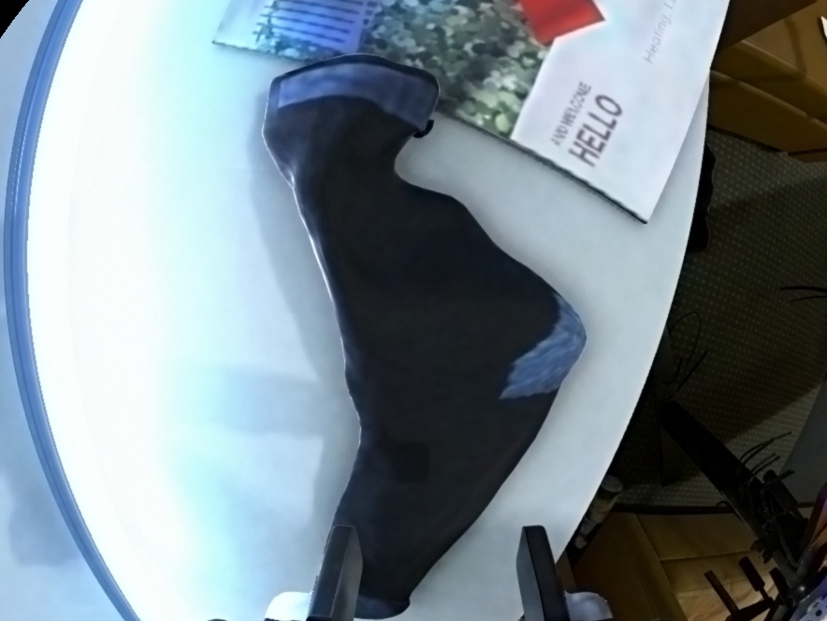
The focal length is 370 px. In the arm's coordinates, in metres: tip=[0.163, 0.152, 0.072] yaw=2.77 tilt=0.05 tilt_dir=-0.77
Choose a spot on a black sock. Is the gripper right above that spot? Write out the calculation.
Black sock: pixel (445, 446)
Spot straight below the gripper: (444, 471)
Error right in the picture ≈ 0.000 m
Error up in the picture ≈ 0.013 m
Picture right, in the arm's axes = (cos(yaw), sin(yaw)) = (cos(2.77), sin(2.77)) = (-0.932, 0.363)
Picture up, in the arm's axes = (-sin(yaw), cos(yaw)) = (-0.363, -0.932)
Move = error right × picture right + error up × picture up = 0.000 × (-0.932, 0.363) + 0.013 × (-0.363, -0.932) = (-0.005, -0.012) m
Goal = tip + move = (0.163, 0.152) + (-0.005, -0.012) = (0.158, 0.140) m
Distance to move = √((-0.005)² + (-0.012)²) = 0.013 m
Lined up (within 0.02 m)? 0.013 < 0.02, so yes
